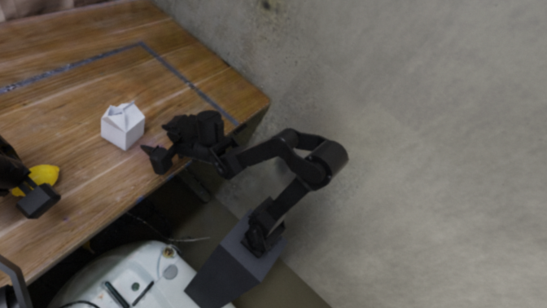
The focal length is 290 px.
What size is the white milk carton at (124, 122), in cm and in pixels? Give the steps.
Actual size: about 12.3 cm
Opposite edges: (111, 142), (135, 106)
Size in the image = sqrt((135 - 111)^2 + (142 - 106)^2) = 43 px
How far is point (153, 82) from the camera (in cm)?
97.6
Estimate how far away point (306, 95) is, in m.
1.037
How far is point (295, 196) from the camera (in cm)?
55.2
